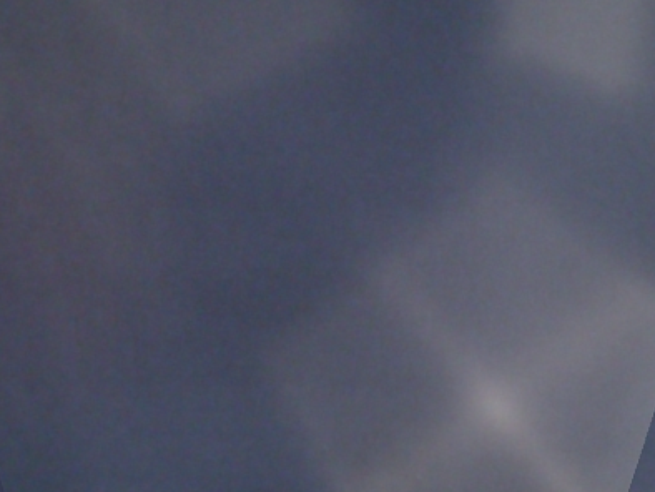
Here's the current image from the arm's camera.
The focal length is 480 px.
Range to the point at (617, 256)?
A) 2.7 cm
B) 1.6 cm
A) 2.7 cm
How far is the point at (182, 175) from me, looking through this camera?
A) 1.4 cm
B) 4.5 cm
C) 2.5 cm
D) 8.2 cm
C) 2.5 cm
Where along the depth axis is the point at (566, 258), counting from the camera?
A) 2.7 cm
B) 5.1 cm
A) 2.7 cm
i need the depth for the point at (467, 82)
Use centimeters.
2.3 cm.
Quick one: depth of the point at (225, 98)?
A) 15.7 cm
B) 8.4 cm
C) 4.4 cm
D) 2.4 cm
D) 2.4 cm
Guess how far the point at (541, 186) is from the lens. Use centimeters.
2.5 cm.
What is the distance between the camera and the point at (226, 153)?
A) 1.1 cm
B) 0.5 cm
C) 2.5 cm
C) 2.5 cm
